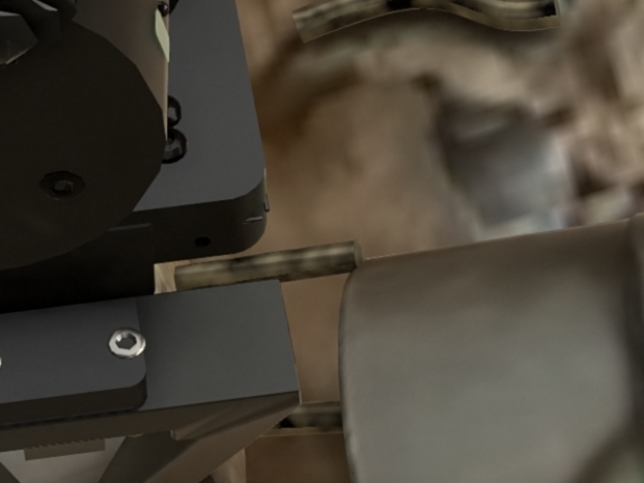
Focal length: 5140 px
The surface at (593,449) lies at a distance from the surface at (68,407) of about 10.4 cm.
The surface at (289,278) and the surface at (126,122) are 20.8 cm apart.
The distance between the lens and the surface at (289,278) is 82.2 cm.
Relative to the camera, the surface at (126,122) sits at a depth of 61.6 cm.
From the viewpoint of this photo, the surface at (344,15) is 87.6 cm away.
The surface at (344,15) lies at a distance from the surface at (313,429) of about 8.8 cm.
